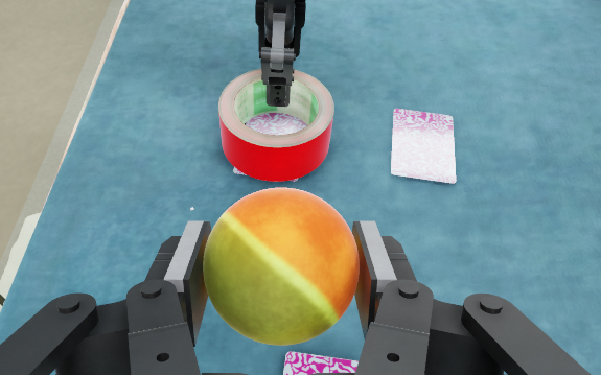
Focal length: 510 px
The red tape roll at (270,160) appears at a camera distance of 422 mm.
From the lens, pixel (476,179) is about 463 mm away.
Between pixel (422,168) and pixel (204,39), the lens is nearest to pixel (422,168).
The difference in camera distance, pixel (461,158) minus pixel (439,345), is 357 mm.
Pixel (542,284) appears at a camera distance of 400 mm.
